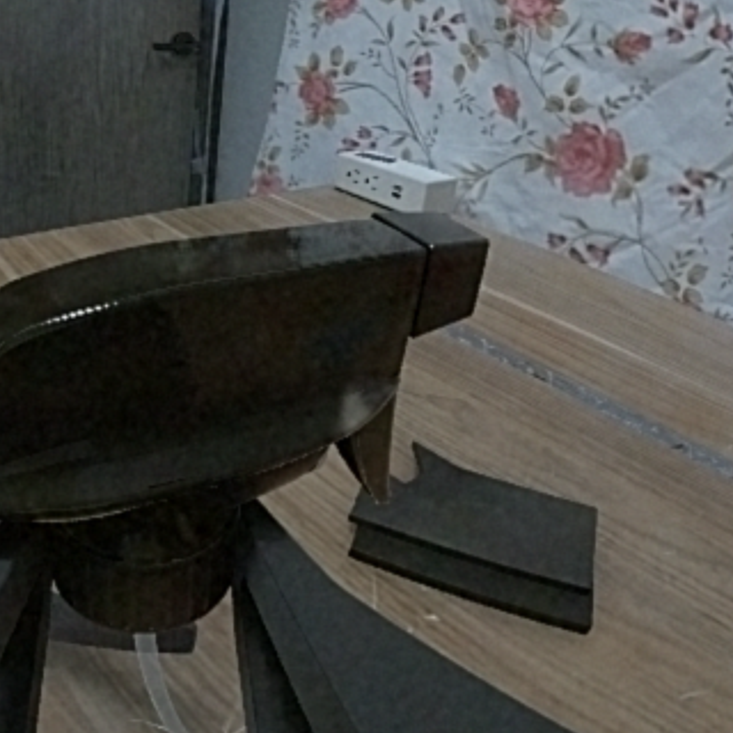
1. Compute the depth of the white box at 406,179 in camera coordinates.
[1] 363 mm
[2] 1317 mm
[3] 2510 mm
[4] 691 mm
4
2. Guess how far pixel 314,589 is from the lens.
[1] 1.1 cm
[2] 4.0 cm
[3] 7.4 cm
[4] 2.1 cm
3
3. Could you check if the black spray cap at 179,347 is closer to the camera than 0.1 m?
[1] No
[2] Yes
2
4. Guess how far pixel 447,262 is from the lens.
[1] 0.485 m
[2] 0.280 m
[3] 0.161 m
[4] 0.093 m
4
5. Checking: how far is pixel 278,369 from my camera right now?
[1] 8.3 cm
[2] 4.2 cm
1
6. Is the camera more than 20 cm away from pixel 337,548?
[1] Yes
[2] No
1
